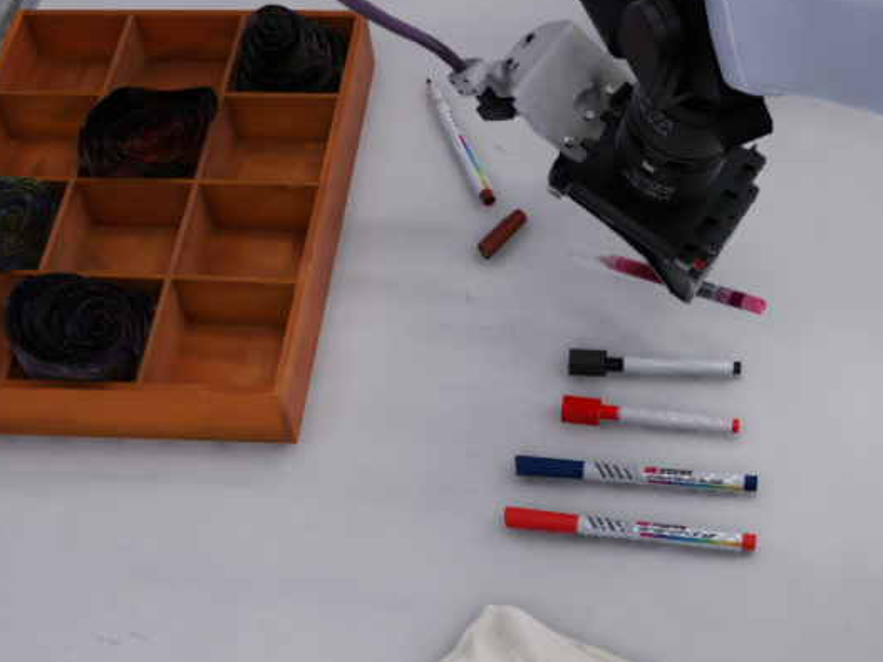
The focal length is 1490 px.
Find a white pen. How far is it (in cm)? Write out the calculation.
Position in the image: (733, 483)
Edges: (583, 469), (756, 483)
Size in the image = √((756 − 583)² + (483 − 469)²) = 174 px
Real size ≈ 10.0 cm
Distance = focal length × real size / size in the image = 1490 × 10.0 / 174 = 85.6 cm
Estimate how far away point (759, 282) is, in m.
0.956
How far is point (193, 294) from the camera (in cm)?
93.1
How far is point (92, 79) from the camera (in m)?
1.103
